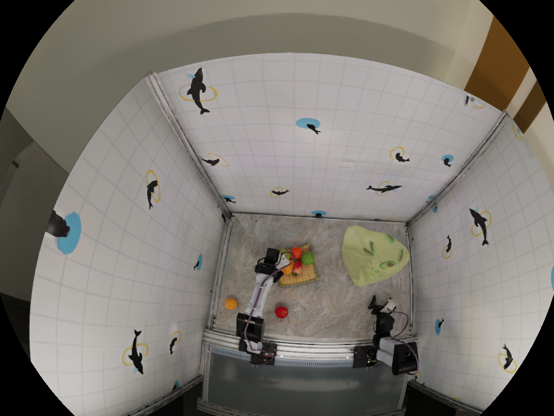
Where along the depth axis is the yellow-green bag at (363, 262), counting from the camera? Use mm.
The depth is 1038 millimeters.
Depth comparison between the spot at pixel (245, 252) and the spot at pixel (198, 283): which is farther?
The spot at pixel (245, 252), it's more distant.
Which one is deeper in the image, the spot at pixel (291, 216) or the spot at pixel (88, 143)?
The spot at pixel (291, 216) is deeper.
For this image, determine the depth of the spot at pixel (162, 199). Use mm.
The camera is 623 millimeters from the spot at pixel (162, 199).
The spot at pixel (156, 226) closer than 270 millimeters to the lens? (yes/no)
no
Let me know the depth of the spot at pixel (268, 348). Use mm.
It's roughly 855 millimeters from the lens.
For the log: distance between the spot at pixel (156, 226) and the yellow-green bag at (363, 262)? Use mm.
That's roughly 1038 millimeters.
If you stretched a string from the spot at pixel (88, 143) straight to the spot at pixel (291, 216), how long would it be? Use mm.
1108 millimeters
